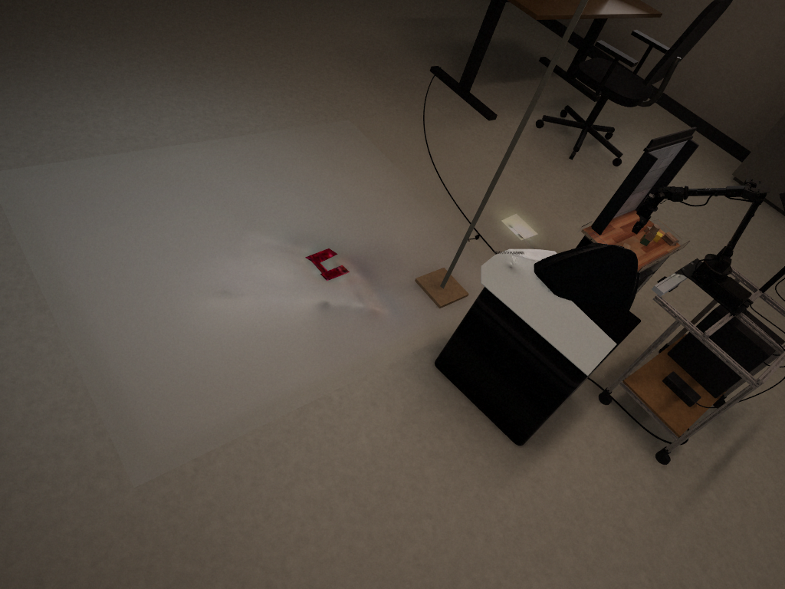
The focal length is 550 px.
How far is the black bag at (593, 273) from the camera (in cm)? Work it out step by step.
Actual size ≈ 36.1 cm
Opposite edges: (533, 265), (639, 279)
Size in the image = √((639 − 533)² + (279 − 265)²) = 107 px
Depth = focal length × actual size ÷ size in the image = 550 × 36.1 ÷ 107 = 185.6 cm
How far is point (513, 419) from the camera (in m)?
1.994
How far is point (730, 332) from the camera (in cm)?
211.8
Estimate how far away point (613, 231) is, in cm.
218.5
